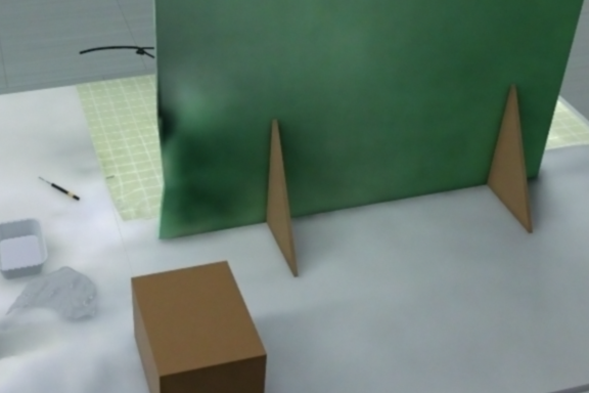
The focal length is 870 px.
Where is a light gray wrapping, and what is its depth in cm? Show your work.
Location: (75, 289)
Opposite edges: (23, 290), (96, 293)
Apparent span = sqrt((96 - 23)**2 + (293 - 290)**2) = 73 px
True span ~ 16.4 cm
Depth = focal length * true span / apparent span = 870 * 16.4 / 73 = 195.5 cm
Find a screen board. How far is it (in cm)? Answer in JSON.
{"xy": [410, 103], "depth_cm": 202.7}
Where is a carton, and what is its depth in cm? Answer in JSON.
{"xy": [216, 344], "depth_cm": 158.6}
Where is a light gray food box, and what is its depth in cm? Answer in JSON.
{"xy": [13, 248], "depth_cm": 204.9}
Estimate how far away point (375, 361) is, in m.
1.776
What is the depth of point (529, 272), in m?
1.989
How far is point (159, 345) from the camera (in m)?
1.584
